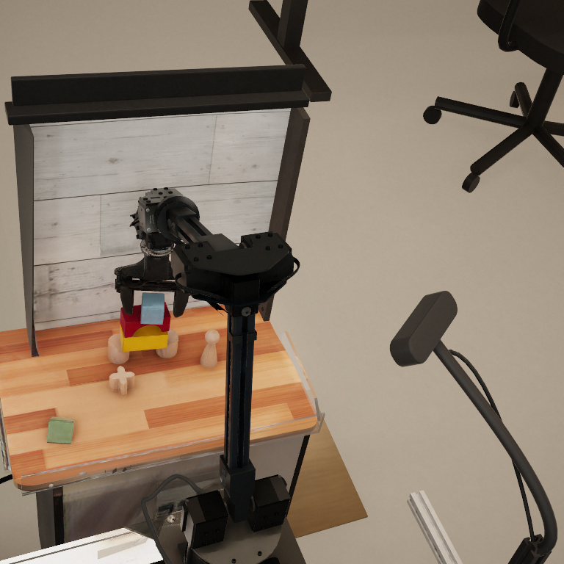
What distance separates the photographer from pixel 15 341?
118.9cm

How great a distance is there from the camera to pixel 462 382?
31.00 inches

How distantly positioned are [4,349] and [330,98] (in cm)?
187.6

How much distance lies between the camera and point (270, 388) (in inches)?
47.18

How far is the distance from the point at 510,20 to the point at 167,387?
5.158 feet

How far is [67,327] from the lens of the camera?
4.010ft

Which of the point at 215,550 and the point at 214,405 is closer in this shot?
the point at 215,550

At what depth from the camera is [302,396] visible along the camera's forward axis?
3.925 ft

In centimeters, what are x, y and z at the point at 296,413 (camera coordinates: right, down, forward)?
(1.9, 17.8, 117.2)

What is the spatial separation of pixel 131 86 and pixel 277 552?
21.94 inches

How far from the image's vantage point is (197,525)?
33.28 inches

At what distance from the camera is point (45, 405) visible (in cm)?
112.0

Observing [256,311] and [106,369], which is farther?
[106,369]

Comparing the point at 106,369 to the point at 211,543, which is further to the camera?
the point at 106,369

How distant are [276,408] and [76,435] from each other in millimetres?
265

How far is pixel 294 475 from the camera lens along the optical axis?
126.3cm

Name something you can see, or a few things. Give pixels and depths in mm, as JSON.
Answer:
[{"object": "wooden cross block", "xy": [120, 382], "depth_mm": 1133}, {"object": "green triangular block", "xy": [64, 434], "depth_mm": 1080}, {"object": "blue cube", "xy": [152, 306], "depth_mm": 1114}, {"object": "wooden cylinder", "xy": [112, 344], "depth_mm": 1173}]

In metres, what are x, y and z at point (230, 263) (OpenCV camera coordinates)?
(-0.044, -0.016, 0.747)
